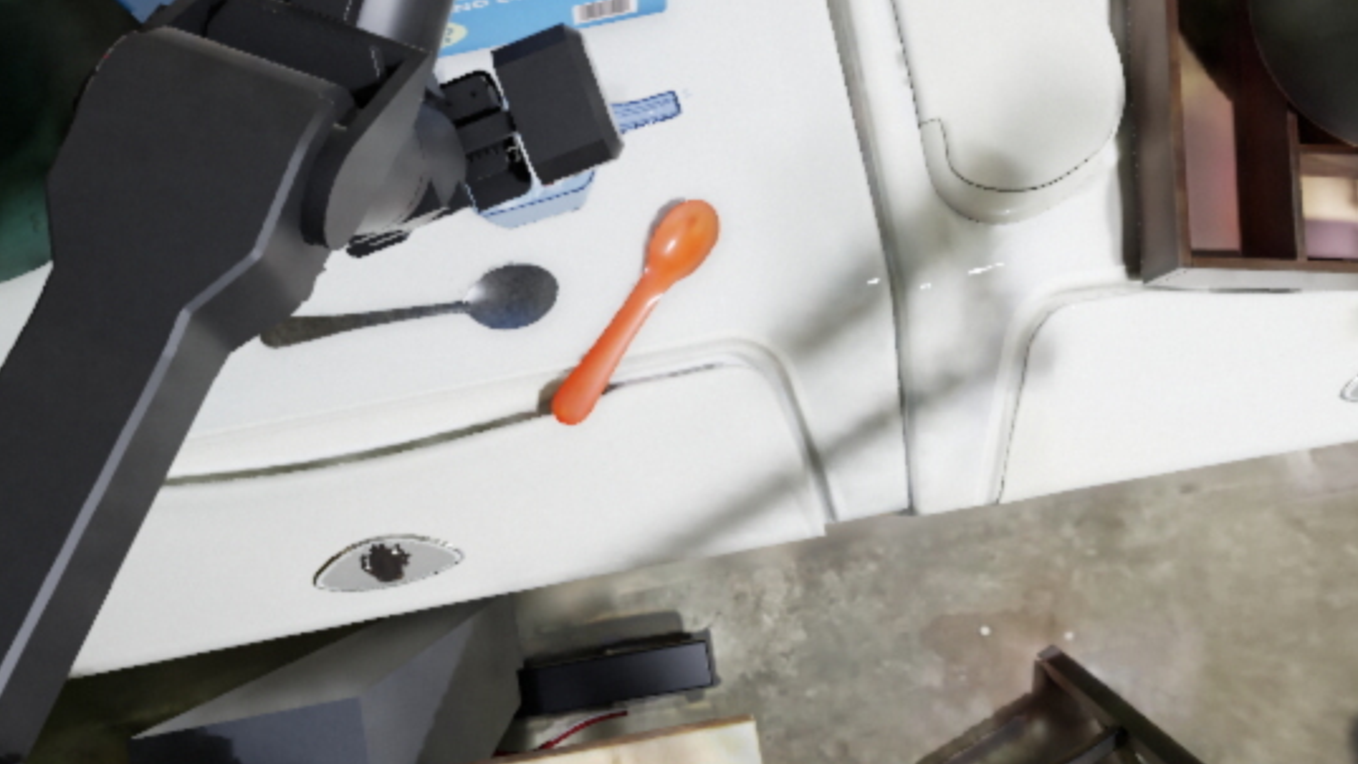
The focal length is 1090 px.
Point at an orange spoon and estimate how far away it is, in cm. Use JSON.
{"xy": [689, 244], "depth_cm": 67.0}
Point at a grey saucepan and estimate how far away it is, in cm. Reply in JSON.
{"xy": [1303, 39], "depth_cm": 59.7}
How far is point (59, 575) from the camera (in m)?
0.264
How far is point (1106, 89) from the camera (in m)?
0.672
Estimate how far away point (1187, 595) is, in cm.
154.3
